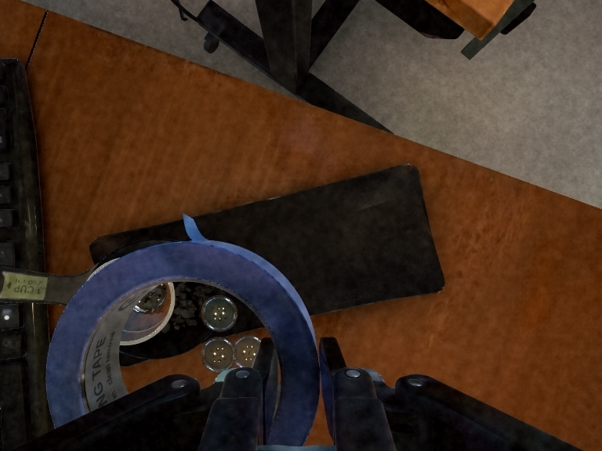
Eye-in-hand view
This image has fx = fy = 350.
Tell me by how much the surface at (x=192, y=184) is farther from the camera than the surface at (x=106, y=312).

16.1 cm

Next: depth of the surface at (x=128, y=60) minus depth of the blue tape roll near (x=92, y=327).

16.2 cm

How much distance lies between the blue tape roll near (x=92, y=327) and the surface at (x=192, y=184), point to point?

17.8 cm

Of the surface at (x=15, y=203) and the surface at (x=374, y=402), which one is farther from the camera?

The surface at (x=15, y=203)

Estimate how far the surface at (x=435, y=395) lies from the surface at (x=15, y=203) in the physical scene.

33.9 cm

From the camera, how far is the surface at (x=547, y=135)?

106.4 cm

Length of the straight line joining the surface at (x=128, y=60) and the surface at (x=106, y=312)?

25.0 cm

